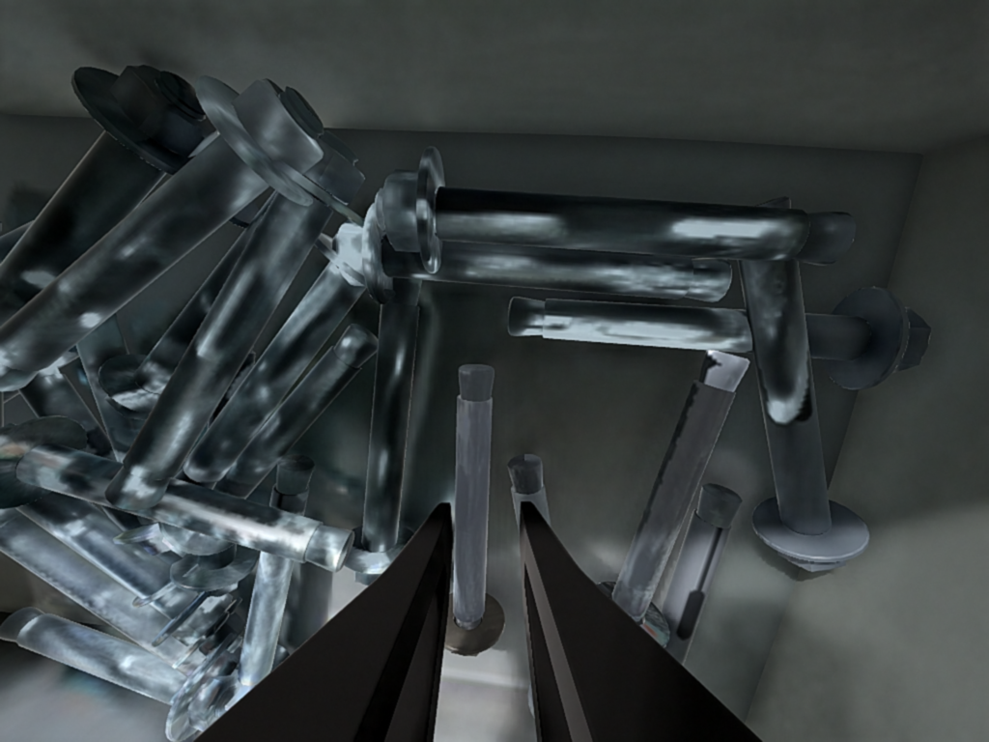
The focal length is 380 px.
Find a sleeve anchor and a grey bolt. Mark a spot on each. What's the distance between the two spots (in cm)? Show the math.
Sleeve anchor: at (49, 446), depth ≈ 8.9 cm
Grey bolt: at (528, 470), depth ≈ 10.1 cm
Difference across the image ≈ 11.4 cm
Depth difference = 10.1 - 8.9 = 1.2 cm
Straight-line distance = √(difference across the image² + depth difference²) = √(11.4² + 1.2²) = 11.5 cm
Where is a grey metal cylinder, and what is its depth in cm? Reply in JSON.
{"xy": [471, 604], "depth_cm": 10.9}
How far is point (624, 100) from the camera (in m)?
0.072
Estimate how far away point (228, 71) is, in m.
0.067
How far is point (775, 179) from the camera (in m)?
0.087
